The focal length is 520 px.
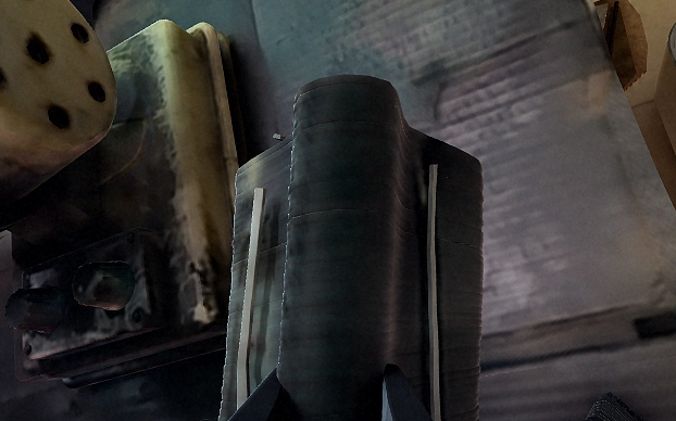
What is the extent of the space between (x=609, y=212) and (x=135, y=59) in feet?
0.97

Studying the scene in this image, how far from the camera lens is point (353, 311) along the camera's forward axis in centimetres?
9.8

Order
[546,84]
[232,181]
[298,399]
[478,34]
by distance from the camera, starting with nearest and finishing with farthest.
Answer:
1. [298,399]
2. [546,84]
3. [478,34]
4. [232,181]

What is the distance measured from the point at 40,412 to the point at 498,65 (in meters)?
0.41

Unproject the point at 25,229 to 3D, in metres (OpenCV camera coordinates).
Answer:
(-0.197, 0.012, 0.328)

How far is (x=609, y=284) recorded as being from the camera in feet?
0.81

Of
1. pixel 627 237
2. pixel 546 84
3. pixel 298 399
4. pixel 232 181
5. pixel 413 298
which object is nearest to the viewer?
pixel 298 399

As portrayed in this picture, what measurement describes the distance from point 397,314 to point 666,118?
2.905 ft

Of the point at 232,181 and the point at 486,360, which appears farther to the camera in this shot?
the point at 232,181

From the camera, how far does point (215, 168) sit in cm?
32.9

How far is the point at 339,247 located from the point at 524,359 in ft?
0.64

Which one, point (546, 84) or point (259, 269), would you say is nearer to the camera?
point (259, 269)

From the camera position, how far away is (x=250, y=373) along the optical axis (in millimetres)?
128

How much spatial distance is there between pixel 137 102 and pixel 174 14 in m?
0.12

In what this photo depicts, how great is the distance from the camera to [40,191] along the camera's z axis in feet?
0.93

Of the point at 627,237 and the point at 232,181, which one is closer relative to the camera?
the point at 627,237

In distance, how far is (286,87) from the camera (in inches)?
13.92

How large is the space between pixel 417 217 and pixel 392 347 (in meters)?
0.03

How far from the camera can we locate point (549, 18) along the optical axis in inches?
11.35

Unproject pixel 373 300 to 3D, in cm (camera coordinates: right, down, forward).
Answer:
(0.7, 1.7, 10.0)

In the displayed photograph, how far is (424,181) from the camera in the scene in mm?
129

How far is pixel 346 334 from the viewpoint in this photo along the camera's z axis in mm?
97

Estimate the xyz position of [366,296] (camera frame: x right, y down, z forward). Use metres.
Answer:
(0.005, 0.016, 0.099)
